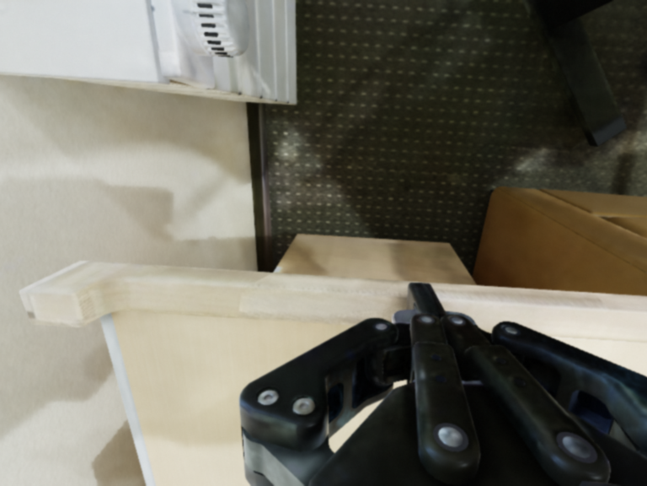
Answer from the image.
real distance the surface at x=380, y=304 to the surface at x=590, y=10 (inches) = 26.1
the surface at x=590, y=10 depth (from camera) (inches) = 18.7
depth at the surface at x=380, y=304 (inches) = 6.6
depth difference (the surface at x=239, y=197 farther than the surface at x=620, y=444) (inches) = 24.8
